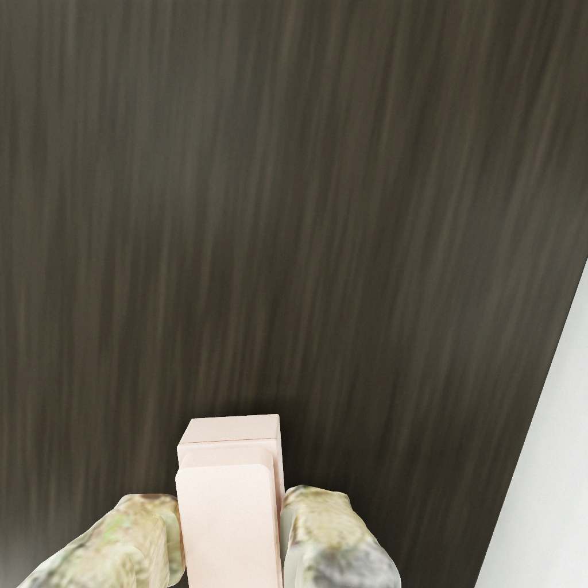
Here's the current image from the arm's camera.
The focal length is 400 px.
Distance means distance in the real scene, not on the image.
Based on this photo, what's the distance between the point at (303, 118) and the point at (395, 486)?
Looks like 9.4cm.

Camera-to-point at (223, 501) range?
Estimated at 7.0cm.

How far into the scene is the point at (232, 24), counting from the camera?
Roughly 8.2cm.

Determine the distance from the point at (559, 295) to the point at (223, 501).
They're about 8.6cm apart.

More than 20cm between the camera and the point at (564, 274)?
No

